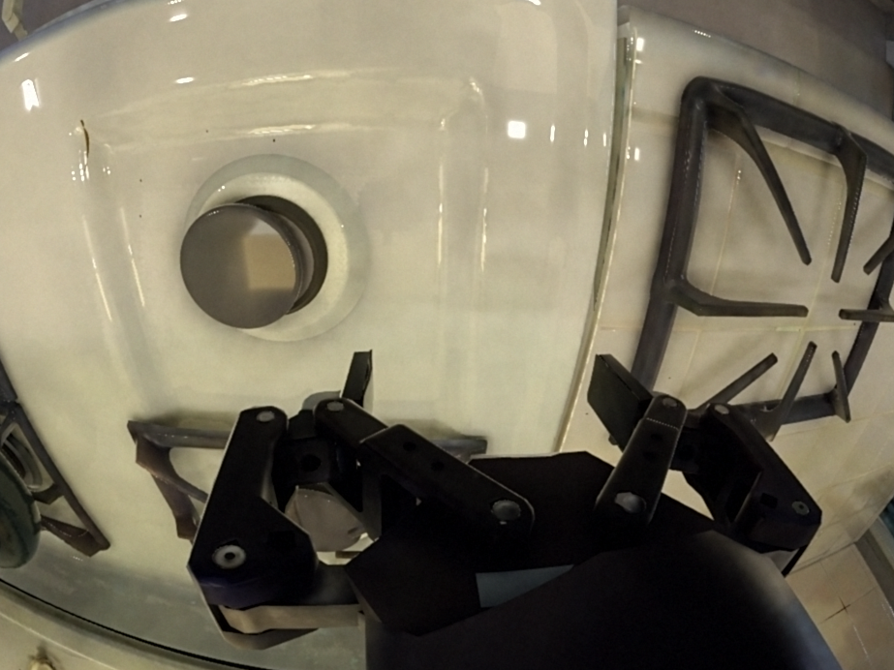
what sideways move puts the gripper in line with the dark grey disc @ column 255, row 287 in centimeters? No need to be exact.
11 centimetres left.
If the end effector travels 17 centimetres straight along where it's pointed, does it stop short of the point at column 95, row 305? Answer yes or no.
no
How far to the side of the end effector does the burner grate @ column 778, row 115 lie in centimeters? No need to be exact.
Approximately 17 centimetres right.
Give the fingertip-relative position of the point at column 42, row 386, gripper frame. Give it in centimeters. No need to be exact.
It's 33 centimetres left, 7 centimetres down and 8 centimetres forward.
